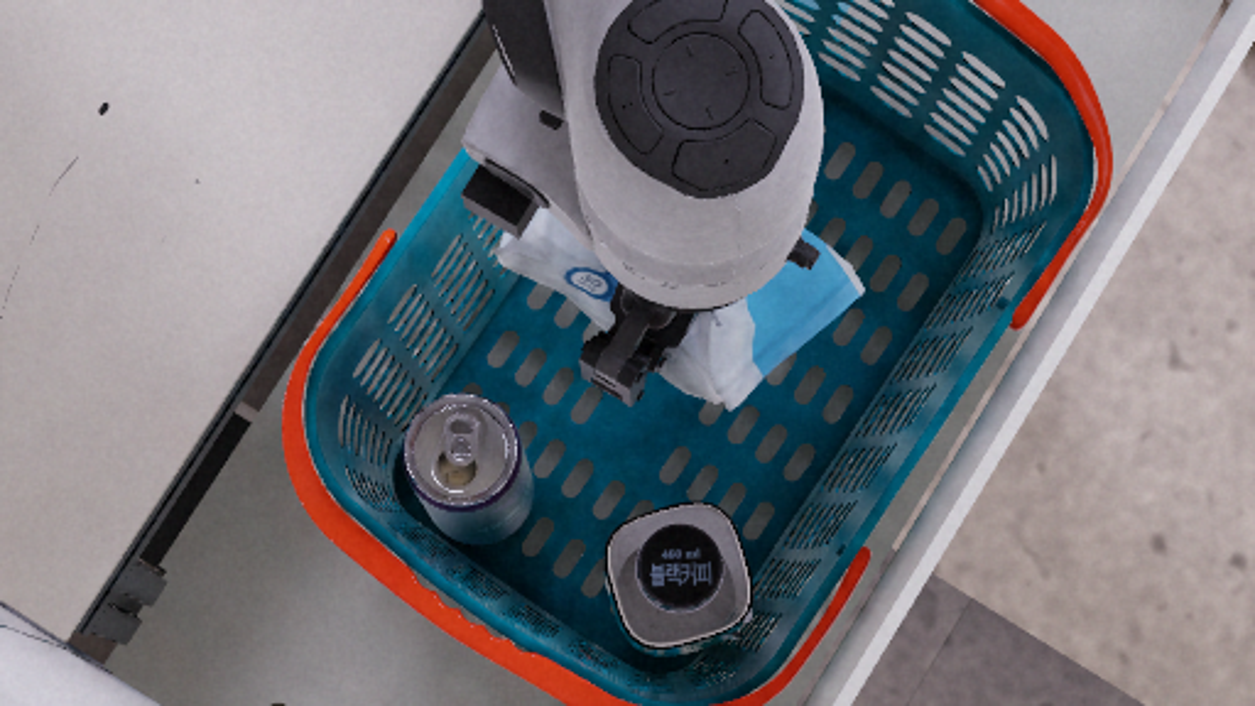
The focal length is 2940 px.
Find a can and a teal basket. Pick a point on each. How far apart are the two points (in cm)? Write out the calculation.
Can: pixel (496, 484), depth ≈ 137.5 cm
Teal basket: pixel (520, 584), depth ≈ 151.9 cm
Difference across the image ≈ 5.9 cm
Depth difference = 151.9 - 137.5 = 14.4 cm
Total distance = √(difference across the image² + depth difference²) = √(5.9² + 14.4²) = 15.6 cm
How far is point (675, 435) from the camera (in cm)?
153.0
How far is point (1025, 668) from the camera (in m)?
2.17
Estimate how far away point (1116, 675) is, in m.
2.17
